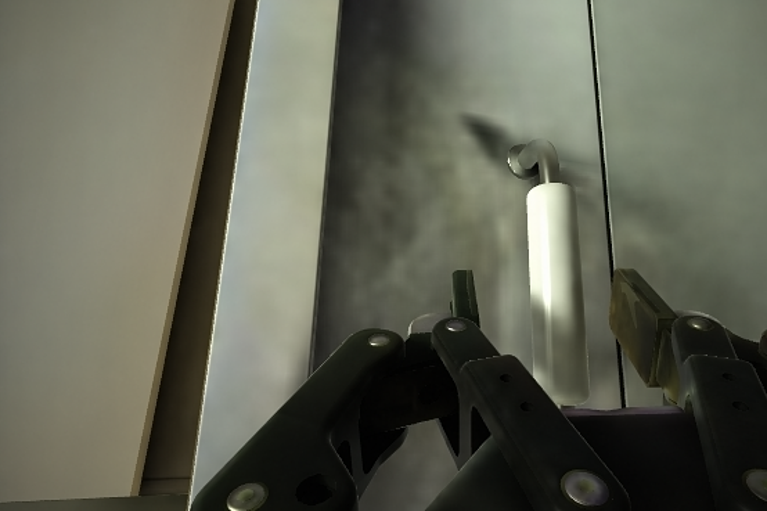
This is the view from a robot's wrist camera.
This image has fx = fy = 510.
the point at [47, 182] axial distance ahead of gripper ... 12.4 cm
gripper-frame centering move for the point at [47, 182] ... Left by 25.8 cm, up by 1.1 cm
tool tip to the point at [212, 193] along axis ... 17.0 cm
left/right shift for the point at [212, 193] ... Left by 18.7 cm
